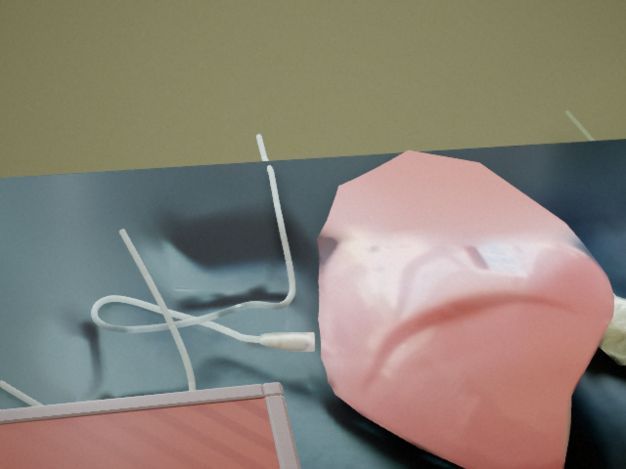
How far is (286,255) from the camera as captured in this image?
103.0 centimetres

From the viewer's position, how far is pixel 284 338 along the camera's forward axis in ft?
3.17

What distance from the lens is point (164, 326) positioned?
0.96 m

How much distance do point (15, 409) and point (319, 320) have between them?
0.931 ft

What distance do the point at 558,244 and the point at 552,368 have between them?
10.5 centimetres

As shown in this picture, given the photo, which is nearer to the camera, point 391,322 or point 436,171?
point 391,322

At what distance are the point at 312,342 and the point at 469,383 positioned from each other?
11.4 centimetres

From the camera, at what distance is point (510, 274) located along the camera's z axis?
0.94m

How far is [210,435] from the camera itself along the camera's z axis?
70.9 cm

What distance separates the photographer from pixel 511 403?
0.89 meters

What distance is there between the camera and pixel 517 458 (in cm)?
89.8

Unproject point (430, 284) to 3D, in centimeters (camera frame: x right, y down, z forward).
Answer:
(6.6, 2.8, 94.1)

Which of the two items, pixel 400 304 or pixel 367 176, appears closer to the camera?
pixel 400 304

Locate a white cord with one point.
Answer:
[155,289]

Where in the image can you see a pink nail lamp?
(431,341)

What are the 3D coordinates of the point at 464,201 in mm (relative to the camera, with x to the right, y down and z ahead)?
(93, -20, 1043)

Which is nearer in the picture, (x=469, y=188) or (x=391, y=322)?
(x=391, y=322)

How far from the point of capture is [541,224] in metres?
1.00

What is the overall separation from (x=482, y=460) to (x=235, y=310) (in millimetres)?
166
